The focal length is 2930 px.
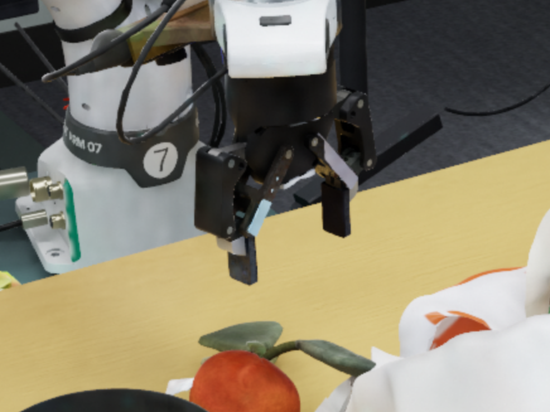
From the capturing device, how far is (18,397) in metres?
2.256

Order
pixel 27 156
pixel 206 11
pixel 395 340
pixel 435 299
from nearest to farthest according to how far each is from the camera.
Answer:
pixel 206 11 → pixel 435 299 → pixel 395 340 → pixel 27 156

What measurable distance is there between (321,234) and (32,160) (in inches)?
22.57

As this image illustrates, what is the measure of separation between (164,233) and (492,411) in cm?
66.3

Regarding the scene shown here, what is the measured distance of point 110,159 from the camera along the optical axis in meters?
2.580

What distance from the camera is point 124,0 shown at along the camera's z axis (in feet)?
8.281

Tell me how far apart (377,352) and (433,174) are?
18.86 inches

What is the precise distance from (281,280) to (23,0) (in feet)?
3.356

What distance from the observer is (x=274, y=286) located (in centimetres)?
241.8

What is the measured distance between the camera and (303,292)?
240.5 centimetres

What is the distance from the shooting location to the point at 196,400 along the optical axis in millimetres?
2149

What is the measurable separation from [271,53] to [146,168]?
723mm

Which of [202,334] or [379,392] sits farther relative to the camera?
[202,334]

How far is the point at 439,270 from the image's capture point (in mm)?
2435

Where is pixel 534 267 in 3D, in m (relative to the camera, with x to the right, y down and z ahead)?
(0.187, 0.045, 2.110)

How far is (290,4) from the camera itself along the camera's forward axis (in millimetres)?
1903

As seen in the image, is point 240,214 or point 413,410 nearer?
point 413,410

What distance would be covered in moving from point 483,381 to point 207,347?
325 millimetres

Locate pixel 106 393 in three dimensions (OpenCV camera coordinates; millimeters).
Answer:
(-122, 136, 2119)

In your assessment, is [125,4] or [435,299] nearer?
[435,299]

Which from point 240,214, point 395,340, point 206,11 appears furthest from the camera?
point 240,214

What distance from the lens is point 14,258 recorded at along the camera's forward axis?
2688 mm

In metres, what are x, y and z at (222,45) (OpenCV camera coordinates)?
(-0.034, -0.105, 1.923)
